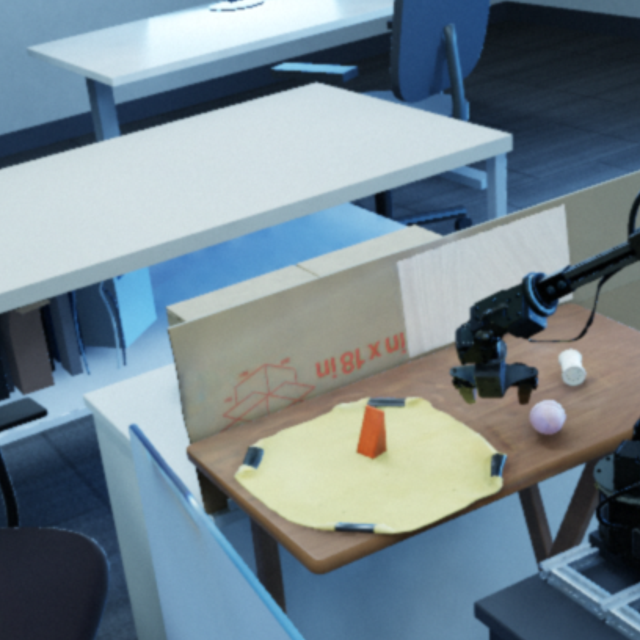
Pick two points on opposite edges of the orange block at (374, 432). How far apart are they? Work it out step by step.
Real span ≈ 6.3 cm
Endpoints: (369, 457), (380, 409)
Span in the image = √((380 - 369)² + (457 - 409)²) = 49 px
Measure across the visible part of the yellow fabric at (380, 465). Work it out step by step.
Real span ≈ 32.5 cm
Endpoints: (238, 470), (504, 462)
Span in the image = √((504 - 238)² + (470 - 462)²) = 266 px
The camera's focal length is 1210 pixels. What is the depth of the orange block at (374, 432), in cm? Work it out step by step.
Distance = focal length · real span / span in the image = 1210 · 6.3 / 49 = 155.6 cm
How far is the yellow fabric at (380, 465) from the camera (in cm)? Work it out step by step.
Distance = focal length · real span / span in the image = 1210 · 32.5 / 266 = 147.8 cm
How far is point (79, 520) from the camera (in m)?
2.809
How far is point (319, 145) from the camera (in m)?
2.612
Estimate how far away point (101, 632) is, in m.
2.424
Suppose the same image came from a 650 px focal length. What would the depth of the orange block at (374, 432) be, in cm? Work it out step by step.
Distance = focal length · real span / span in the image = 650 · 6.3 / 49 = 83.6 cm
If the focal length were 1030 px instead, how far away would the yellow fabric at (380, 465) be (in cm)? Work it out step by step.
Distance = focal length · real span / span in the image = 1030 · 32.5 / 266 = 125.8 cm
